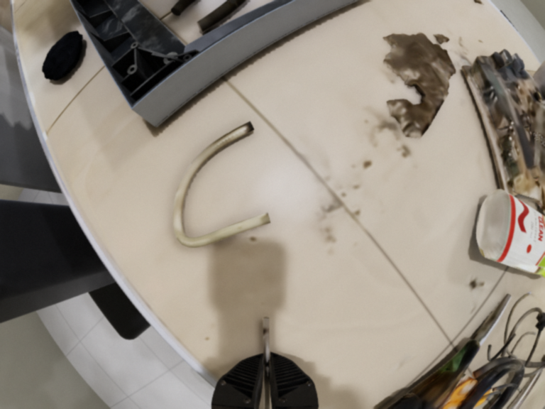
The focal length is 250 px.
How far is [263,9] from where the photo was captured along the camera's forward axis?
17.3 cm

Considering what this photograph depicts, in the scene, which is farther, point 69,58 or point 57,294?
point 57,294

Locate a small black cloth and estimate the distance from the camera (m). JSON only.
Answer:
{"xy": [63, 55], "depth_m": 0.158}

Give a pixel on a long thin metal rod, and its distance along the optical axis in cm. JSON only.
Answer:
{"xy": [267, 343], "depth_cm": 15.7}

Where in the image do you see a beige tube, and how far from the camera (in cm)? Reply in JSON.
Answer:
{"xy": [214, 148], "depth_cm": 16.4}

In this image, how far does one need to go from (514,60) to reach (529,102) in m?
0.05

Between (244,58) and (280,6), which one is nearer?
(280,6)

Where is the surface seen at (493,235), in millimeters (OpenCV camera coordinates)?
(164, 23, 138)

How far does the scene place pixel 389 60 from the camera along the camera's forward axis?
0.17 m

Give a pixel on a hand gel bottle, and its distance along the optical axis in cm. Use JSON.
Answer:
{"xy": [507, 226], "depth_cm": 12.8}

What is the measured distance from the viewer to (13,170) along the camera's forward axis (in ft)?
1.34

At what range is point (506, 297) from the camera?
157 mm

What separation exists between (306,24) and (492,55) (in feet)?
0.62

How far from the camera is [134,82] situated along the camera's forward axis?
146 millimetres

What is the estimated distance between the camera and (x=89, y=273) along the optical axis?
393 millimetres

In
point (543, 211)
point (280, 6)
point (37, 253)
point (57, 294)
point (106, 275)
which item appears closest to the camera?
point (280, 6)

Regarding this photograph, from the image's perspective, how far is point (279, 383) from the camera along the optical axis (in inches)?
4.76

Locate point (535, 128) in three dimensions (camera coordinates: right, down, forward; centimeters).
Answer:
(27.8, -8.0, 15.6)

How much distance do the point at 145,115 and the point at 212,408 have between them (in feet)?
0.58

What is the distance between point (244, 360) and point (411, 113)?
0.710 feet

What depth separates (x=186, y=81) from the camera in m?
0.15
